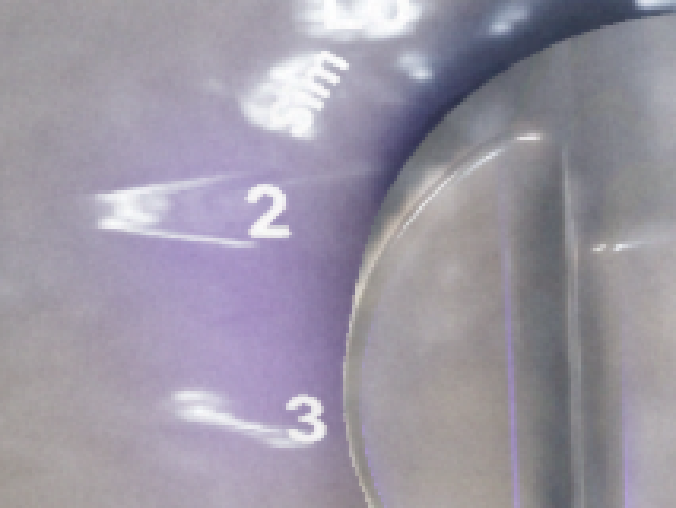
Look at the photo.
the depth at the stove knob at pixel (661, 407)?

13.1 cm

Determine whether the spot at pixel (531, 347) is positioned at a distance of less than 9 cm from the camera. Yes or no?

No

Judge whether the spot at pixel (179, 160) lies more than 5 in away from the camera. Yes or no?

Yes

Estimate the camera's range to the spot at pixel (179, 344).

17.4 cm

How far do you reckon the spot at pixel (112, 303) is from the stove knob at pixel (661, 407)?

5.5 cm

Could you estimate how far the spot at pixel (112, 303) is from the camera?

17.3 cm

